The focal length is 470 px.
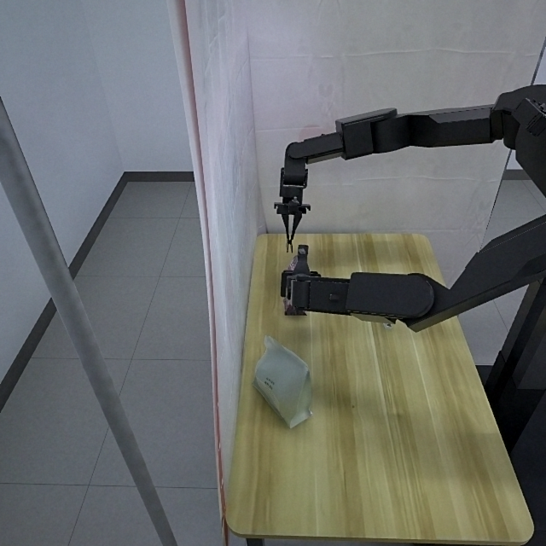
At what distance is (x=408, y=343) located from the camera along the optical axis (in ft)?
4.173

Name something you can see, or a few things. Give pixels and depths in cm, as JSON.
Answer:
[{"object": "pale green tea pouch", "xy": [290, 392], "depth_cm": 102.6}]

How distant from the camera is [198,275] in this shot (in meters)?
2.663

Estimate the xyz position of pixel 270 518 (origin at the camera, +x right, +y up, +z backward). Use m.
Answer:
(-0.006, -0.487, -0.933)

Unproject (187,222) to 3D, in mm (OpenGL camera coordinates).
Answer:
(-563, 333, -3087)

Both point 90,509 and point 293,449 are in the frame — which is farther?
point 90,509

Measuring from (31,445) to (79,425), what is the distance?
0.623ft

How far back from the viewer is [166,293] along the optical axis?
255.9cm

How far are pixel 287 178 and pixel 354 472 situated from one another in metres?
0.755

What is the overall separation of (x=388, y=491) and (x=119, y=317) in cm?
179.5

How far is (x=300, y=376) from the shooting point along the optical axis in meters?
1.002

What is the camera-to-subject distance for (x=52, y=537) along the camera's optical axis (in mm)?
1614

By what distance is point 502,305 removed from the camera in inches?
95.19

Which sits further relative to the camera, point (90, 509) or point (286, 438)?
point (90, 509)

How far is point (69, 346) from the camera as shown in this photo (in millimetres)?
2279

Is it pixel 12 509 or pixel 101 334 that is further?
pixel 101 334

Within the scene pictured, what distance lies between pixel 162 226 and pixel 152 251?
0.265m

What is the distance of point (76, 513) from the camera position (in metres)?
1.674
